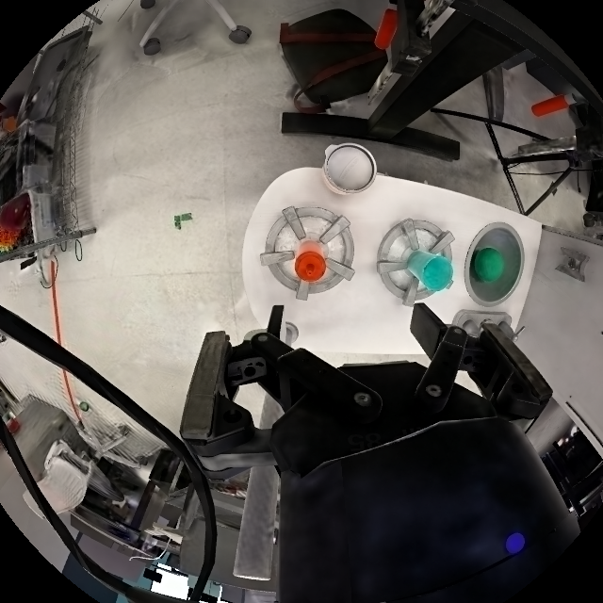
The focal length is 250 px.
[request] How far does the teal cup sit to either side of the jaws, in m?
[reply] 0.164 right
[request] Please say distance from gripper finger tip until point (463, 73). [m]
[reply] 0.401
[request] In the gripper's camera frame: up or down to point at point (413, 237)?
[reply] up
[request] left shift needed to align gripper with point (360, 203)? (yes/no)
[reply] no
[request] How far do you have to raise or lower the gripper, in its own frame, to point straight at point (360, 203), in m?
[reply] 0.066 up
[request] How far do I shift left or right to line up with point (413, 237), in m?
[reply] 0.129 right
